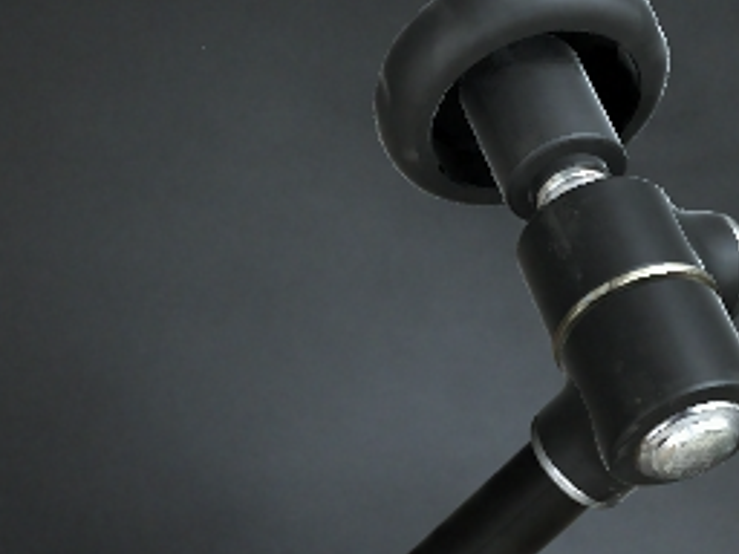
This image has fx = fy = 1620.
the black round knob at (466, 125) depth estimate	15.8 inches
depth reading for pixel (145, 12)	25.3 inches
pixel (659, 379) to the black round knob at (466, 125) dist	4.3 inches
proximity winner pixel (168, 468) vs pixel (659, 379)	pixel (659, 379)
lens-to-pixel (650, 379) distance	12.4 inches
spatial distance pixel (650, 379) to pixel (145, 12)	14.8 inches
